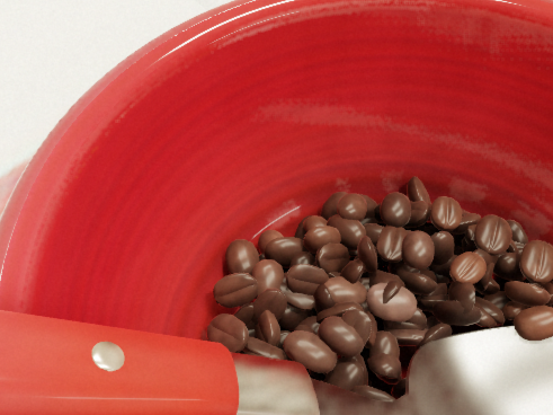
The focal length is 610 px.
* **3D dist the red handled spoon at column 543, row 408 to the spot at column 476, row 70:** 8 centimetres
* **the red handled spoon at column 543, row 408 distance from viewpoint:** 14 centimetres
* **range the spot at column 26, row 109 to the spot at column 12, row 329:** 12 centimetres
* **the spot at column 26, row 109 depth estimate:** 18 centimetres
